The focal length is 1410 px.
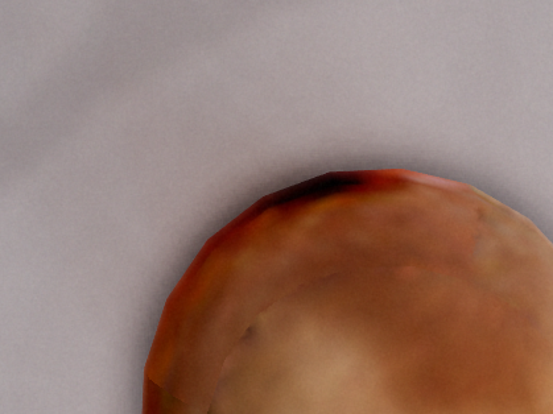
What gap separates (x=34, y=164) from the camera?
0.108m

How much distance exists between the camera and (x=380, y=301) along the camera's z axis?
9.0 cm

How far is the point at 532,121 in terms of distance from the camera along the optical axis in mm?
108

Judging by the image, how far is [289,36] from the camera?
0.352ft

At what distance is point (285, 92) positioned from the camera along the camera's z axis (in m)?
0.108

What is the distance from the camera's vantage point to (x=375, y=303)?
3.53 inches

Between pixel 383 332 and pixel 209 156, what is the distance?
0.082 ft

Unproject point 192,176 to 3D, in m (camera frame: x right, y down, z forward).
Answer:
(-0.006, -0.002, 0.108)

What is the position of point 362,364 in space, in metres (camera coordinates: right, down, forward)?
(0.005, 0.010, 0.090)

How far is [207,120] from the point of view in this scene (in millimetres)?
108

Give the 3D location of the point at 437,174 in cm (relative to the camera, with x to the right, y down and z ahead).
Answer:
(1.2, -0.2, 10.8)

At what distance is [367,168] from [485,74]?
0.011 metres

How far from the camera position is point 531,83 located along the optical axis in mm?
108

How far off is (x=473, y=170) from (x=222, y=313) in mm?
26

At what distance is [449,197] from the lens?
9.1 cm
